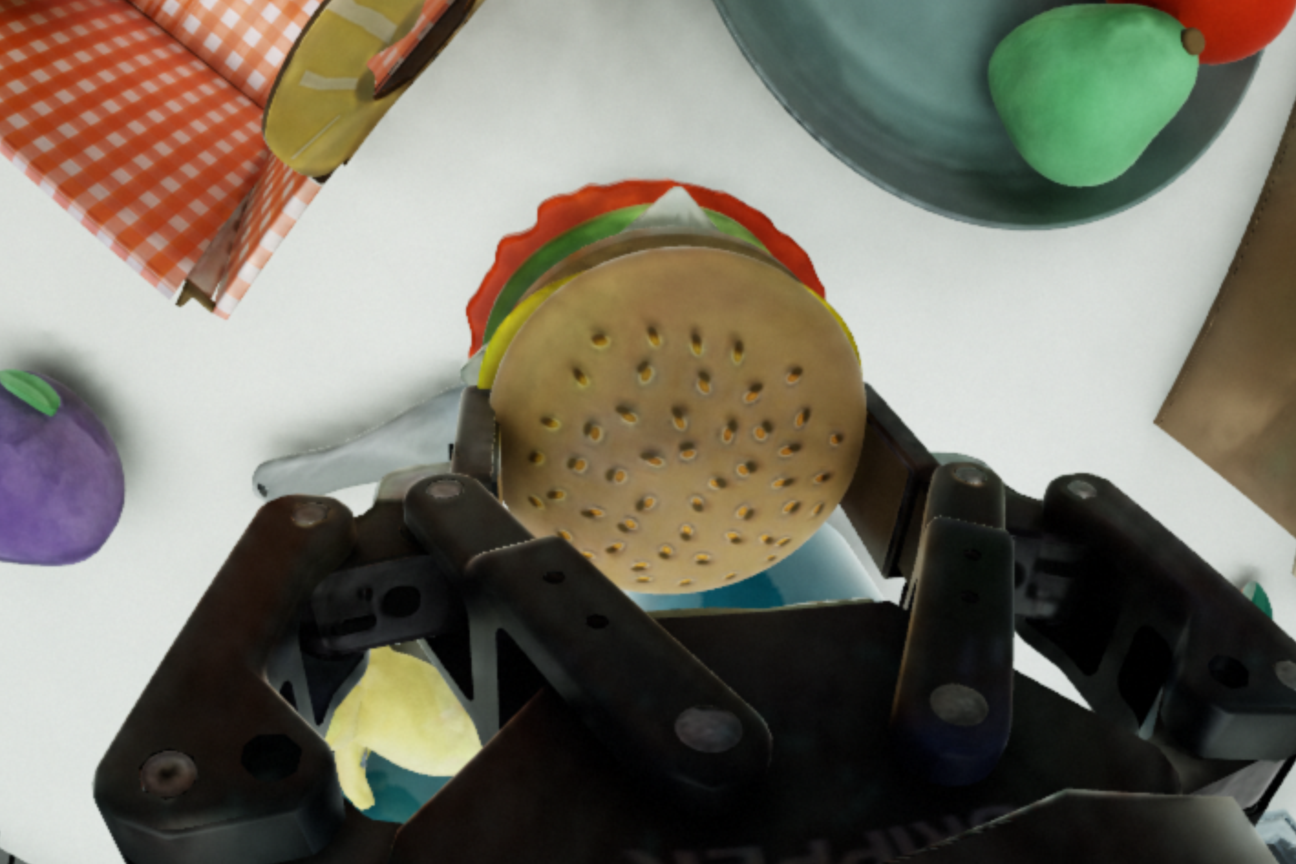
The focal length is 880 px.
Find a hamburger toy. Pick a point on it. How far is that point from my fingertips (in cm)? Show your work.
Where the fingertips would meet: pixel (664, 413), depth ~ 17.2 cm
Hamburger toy: pixel (675, 384), depth ~ 13.3 cm
Ahead = object depth - fingertip depth = 13.3 - 17.2 = -3.9 cm
Right of the fingertips ~ -0.5 cm
Down from the fingertips ~ -0.6 cm
Total distance = sqrt(ahead**2 + right**2 + down**2) = sqrt((-3.9)**2 + (-0.5)**2 + (-0.6)**2) = 4.0 cm
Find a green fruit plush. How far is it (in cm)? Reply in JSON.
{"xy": [1064, 66], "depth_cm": 23.0}
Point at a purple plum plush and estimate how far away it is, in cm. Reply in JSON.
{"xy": [35, 455], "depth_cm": 28.8}
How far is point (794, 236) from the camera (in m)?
0.31
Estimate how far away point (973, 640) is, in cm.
8.1
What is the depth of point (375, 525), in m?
0.12
